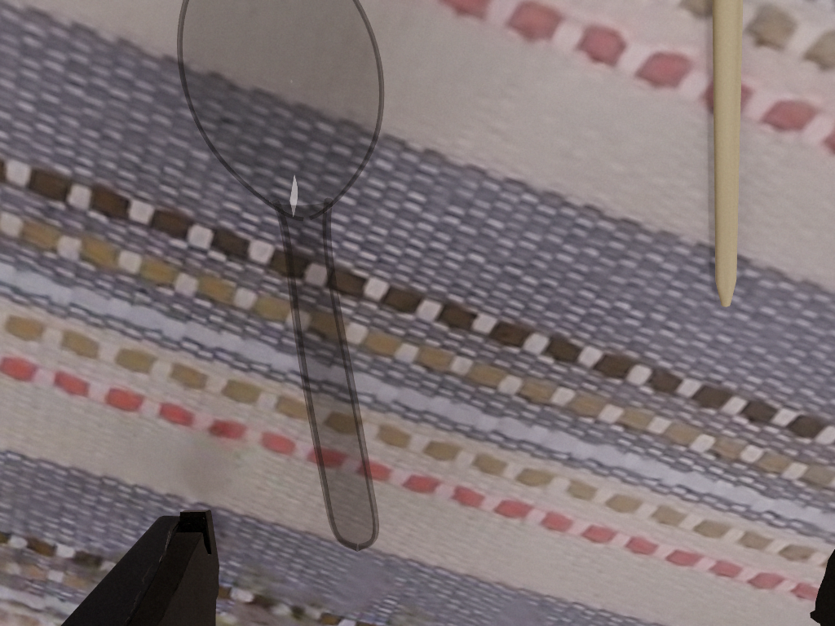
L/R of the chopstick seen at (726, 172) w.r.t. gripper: right
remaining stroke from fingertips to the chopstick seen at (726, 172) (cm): 10.7
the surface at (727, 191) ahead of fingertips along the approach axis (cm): 10.7
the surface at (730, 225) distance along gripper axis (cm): 10.8
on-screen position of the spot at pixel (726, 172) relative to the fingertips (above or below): above
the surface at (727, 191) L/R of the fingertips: right
